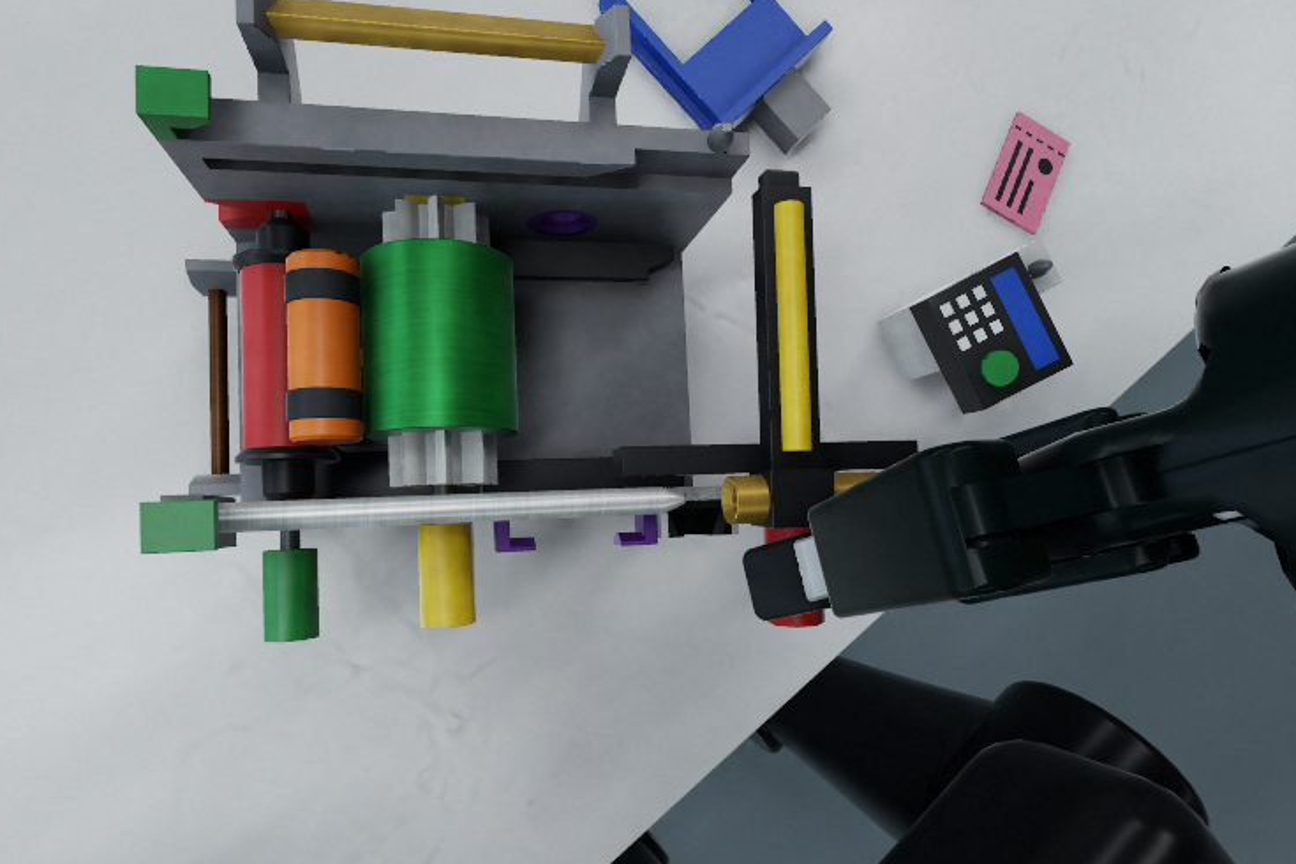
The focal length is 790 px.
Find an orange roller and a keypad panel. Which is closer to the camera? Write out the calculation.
Orange roller: at (328, 346), depth ≈ 23.0 cm
Keypad panel: at (986, 311), depth ≈ 33.1 cm
Comparison: 23.0 < 33.1
Answer: orange roller
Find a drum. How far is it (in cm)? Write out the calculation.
Pixel: (439, 371)
Edge pixels: (434, 194), (442, 484)
Span in the image = √((442 − 434)² + (484 − 194)²) = 290 px
Real span ≈ 8.8 cm
Distance = focal length × real span ÷ span in the image = 790 × 8.8 ÷ 290 = 24.0 cm
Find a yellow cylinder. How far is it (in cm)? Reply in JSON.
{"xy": [459, 603], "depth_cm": 24.3}
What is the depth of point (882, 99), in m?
0.40
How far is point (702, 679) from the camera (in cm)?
35.9
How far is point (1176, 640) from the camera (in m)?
1.31
